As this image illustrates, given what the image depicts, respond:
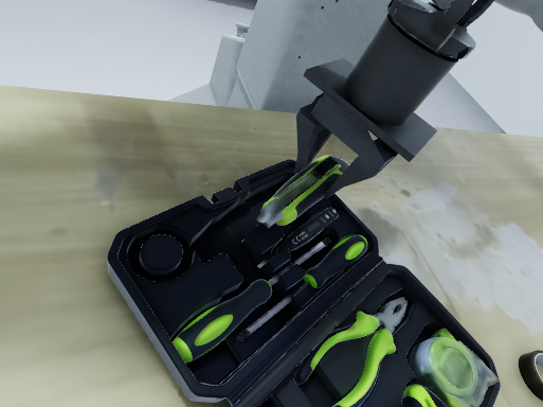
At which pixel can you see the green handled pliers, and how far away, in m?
[353,400], 0.273 m

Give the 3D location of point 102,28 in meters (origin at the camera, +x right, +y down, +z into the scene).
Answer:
(-0.869, -0.898, 1.731)

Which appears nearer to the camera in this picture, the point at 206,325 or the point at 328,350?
the point at 206,325

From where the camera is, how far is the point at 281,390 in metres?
0.26

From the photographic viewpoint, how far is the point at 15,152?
0.32 m

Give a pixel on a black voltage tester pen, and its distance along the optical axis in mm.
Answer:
(294, 243), 340 mm

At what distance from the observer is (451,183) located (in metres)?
0.58

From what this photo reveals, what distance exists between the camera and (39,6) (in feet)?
5.41

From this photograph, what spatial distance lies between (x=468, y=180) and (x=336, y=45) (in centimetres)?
32.5

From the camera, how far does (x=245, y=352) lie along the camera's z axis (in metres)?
0.27

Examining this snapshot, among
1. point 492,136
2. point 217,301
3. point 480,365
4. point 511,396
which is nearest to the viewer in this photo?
point 217,301

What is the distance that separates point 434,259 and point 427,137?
235 mm

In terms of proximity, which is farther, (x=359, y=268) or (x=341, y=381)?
(x=359, y=268)

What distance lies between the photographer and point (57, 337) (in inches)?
9.57

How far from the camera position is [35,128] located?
1.121 feet

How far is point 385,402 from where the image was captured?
286 millimetres

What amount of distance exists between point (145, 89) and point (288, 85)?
1219mm

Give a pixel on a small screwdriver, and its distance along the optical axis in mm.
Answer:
(344, 259), 346 mm

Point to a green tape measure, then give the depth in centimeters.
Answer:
[437, 356], 31.6 centimeters

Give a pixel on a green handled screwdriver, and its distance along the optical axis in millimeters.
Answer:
(209, 335), 250 millimeters

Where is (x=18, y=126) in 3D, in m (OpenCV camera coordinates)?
(-0.254, -0.077, 0.336)
